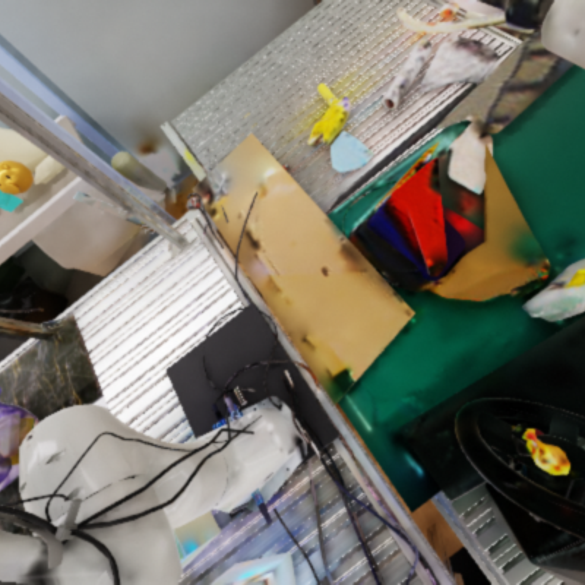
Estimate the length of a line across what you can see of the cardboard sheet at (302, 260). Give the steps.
Actual size ≈ 25.6 cm
Edges: (263, 296), (338, 228)
Size in pixels = √((338 - 263)² + (296 - 228)²) = 101 px
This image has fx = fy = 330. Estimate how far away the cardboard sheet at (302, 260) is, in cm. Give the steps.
Distance from the camera = focal length × actual size / size in pixels = 330 × 25.6 / 101 = 83.6 cm
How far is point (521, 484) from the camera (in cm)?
39.6
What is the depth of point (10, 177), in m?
1.270
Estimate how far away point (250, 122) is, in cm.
107.8
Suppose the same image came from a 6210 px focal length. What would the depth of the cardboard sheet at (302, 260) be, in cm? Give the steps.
Distance from the camera = focal length × actual size / size in pixels = 6210 × 25.6 / 101 = 1574.0 cm
